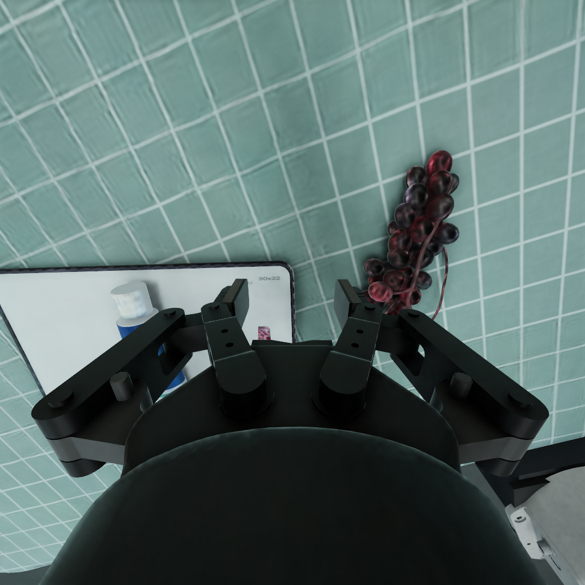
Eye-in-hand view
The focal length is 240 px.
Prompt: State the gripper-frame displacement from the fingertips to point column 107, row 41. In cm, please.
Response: 13.3 cm to the left / 16.0 cm up / 9.2 cm forward

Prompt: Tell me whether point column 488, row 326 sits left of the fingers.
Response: Nope

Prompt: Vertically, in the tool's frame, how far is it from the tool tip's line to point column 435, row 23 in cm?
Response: 17.0 cm up

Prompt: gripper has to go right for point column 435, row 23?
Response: Yep

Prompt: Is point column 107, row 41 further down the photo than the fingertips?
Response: Nope

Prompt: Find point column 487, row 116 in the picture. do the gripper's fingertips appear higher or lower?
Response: Lower

